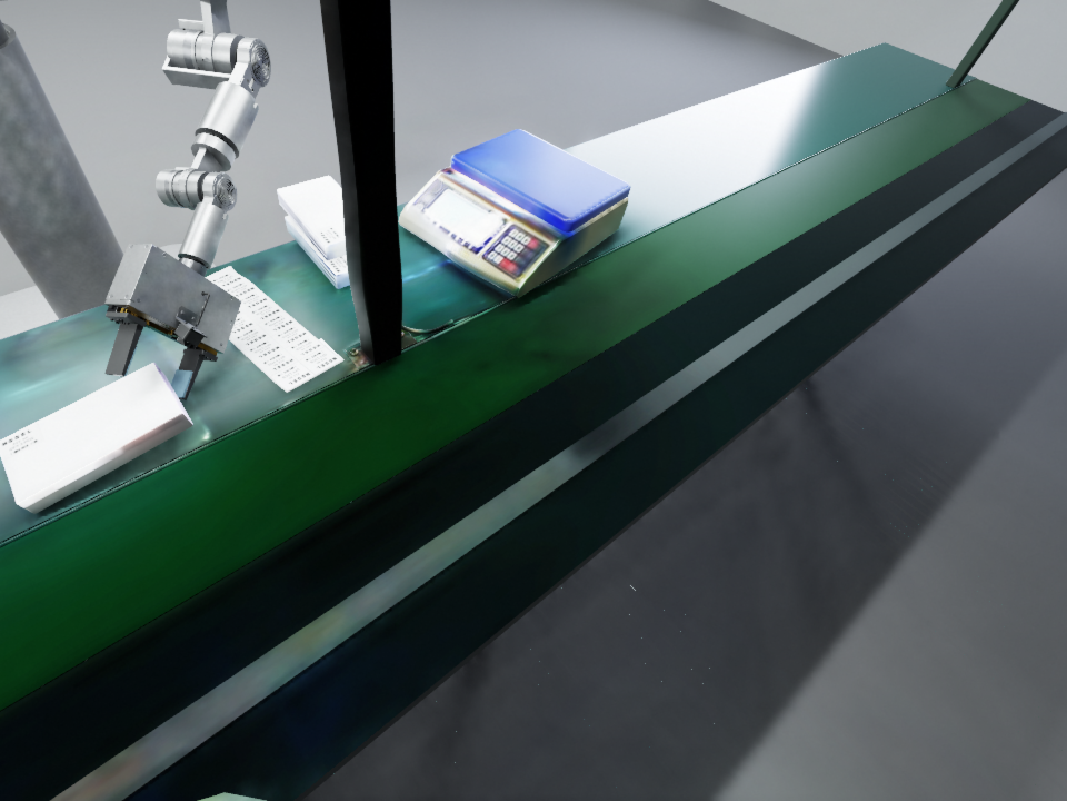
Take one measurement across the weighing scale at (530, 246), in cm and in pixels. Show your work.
Actual size ≈ 36.3 cm
Opposite edges: (399, 218), (589, 250)
Size in the image = sqrt((589 - 399)^2 + (250 - 218)^2) = 193 px
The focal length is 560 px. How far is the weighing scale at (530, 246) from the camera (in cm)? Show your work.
Distance from the camera = focal length * actual size / size in the image = 560 * 36.3 / 193 = 105.3 cm
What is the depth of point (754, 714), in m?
1.29
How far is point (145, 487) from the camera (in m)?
0.70
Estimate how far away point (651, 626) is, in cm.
139.0
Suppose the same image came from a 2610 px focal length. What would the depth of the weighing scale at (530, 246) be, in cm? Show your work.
Distance from the camera = focal length * actual size / size in the image = 2610 * 36.3 / 193 = 490.9 cm
